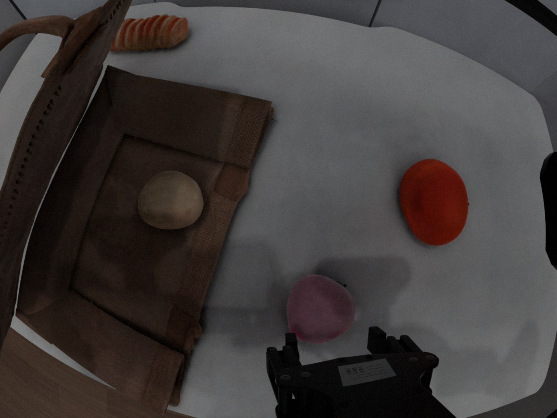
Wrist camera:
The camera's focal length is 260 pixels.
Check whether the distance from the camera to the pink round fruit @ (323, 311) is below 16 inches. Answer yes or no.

yes

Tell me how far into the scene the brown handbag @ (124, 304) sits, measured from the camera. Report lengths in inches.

9.5 inches

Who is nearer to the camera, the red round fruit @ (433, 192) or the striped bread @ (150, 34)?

the red round fruit

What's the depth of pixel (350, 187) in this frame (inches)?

11.1 inches

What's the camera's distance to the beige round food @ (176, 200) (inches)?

8.7 inches

